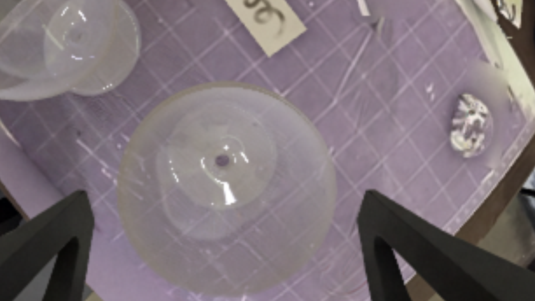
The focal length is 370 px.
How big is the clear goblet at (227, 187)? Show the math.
Actual size ≈ 7.9 cm
Edge pixels: (148, 267), (304, 112)
Size in the image = √((304 − 148)² + (267 − 112)²) = 220 px
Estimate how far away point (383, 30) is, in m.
0.223
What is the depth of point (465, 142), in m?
0.217
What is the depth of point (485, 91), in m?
0.225
